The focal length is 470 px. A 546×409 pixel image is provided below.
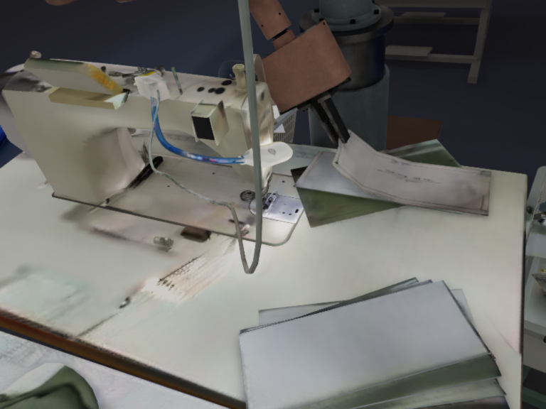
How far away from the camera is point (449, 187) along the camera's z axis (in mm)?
804

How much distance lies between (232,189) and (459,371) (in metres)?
0.504

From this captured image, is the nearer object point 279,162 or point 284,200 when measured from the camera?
point 279,162

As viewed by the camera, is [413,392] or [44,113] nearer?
[413,392]

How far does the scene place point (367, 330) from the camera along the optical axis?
0.604 meters

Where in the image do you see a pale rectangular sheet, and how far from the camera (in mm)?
(425, 184), 816 mm

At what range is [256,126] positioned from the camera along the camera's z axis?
0.680 feet

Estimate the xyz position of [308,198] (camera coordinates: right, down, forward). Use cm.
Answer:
(6.3, -1.1, 83.5)

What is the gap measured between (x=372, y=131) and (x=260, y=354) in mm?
581

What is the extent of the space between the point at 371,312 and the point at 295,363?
0.125 metres

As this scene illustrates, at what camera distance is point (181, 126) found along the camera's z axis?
2.399 feet

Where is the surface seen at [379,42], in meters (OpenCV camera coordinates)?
(0.205, -0.312, 0.897)

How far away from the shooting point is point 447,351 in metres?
0.568

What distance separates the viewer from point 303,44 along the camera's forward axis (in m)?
0.727

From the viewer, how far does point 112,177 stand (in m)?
0.900

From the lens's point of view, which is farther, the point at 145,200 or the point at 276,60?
the point at 145,200

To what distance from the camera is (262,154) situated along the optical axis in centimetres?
67.6

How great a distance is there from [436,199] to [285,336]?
361 millimetres
